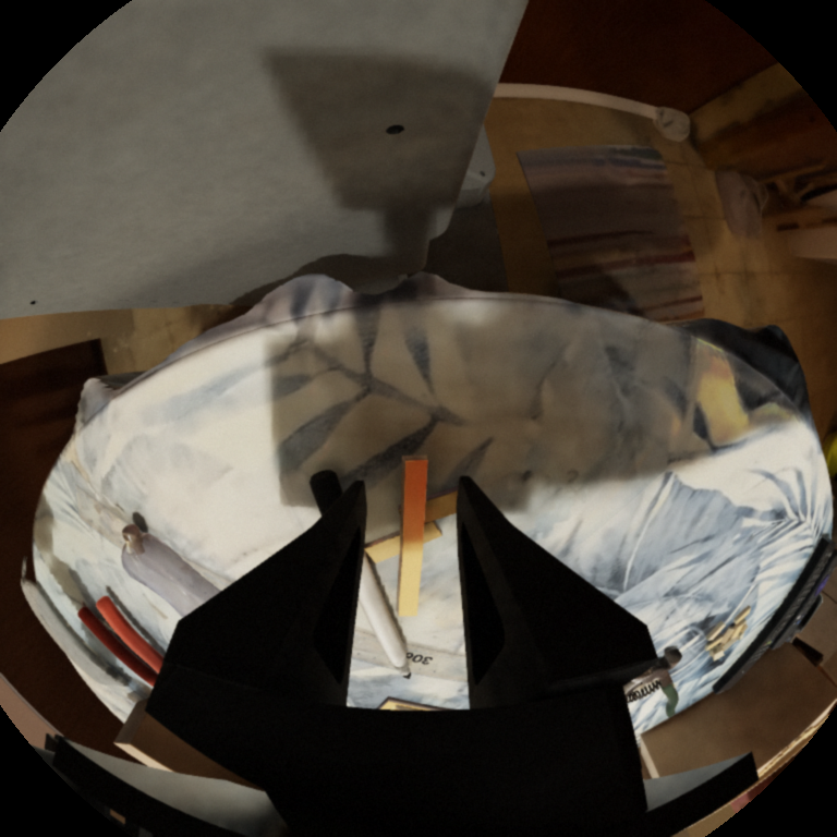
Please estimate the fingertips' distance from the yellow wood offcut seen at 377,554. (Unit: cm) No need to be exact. 6 cm
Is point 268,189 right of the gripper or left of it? left
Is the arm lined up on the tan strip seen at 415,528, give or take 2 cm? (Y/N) N
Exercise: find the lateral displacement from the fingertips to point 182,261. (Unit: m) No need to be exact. left: 0.09 m
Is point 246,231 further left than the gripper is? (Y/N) Y
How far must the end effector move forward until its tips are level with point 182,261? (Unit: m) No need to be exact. 0.04 m
